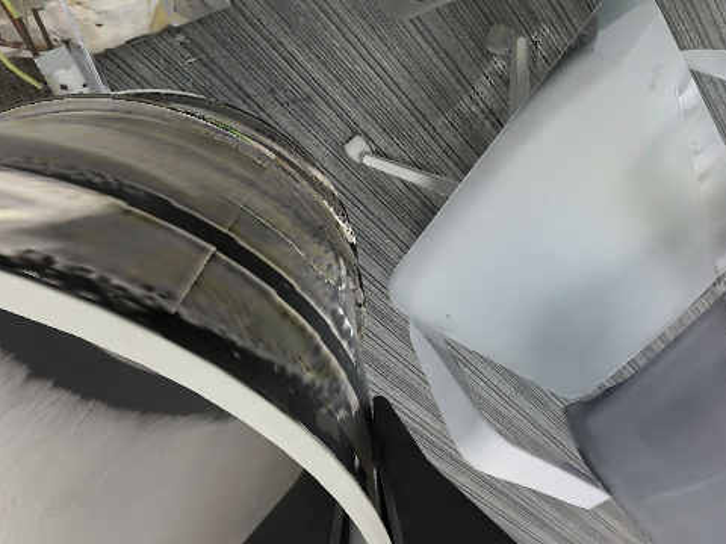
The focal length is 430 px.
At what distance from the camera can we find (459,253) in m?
0.59

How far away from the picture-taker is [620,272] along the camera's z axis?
2.118ft

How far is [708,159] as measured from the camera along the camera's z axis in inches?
23.27

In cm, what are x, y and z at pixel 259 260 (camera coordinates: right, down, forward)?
(-1.9, -0.2, 8.2)

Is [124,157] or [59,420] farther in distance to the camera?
[59,420]

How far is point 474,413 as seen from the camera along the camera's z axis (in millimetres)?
537

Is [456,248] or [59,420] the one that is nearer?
[59,420]

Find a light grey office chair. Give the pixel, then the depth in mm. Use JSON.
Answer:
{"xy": [642, 234], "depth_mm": 622}

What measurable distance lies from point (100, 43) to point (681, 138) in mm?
1015

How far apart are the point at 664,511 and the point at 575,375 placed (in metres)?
0.23

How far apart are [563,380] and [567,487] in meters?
0.20

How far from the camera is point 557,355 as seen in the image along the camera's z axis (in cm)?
69.6

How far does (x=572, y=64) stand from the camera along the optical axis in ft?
1.72

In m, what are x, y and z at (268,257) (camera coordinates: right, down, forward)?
(-0.018, -0.003, 0.085)

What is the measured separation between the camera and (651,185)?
59.1 cm

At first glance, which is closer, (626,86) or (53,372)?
(53,372)

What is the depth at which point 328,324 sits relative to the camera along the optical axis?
0.297 feet

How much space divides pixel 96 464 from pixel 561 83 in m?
0.59
